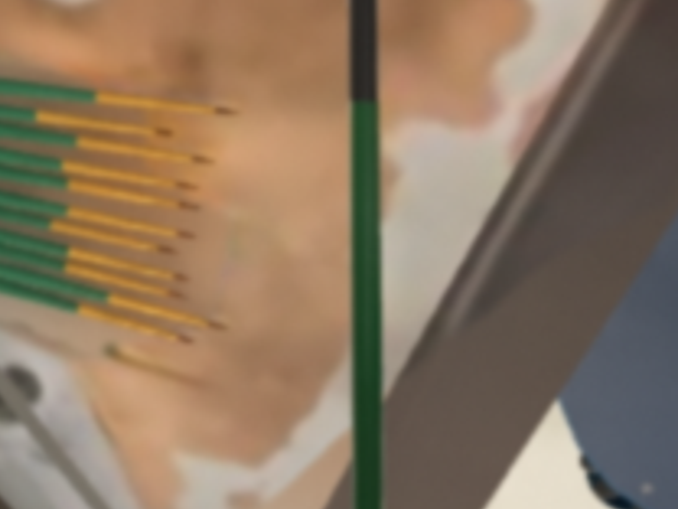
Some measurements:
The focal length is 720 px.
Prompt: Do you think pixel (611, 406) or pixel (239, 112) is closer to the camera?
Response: pixel (239, 112)

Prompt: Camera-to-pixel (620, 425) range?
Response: 75.6cm

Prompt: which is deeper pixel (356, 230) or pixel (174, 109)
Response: pixel (174, 109)

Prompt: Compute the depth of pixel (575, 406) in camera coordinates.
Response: 75.2cm

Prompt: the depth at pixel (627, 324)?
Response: 71.7cm

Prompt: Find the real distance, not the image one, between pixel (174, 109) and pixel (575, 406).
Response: 65.6cm

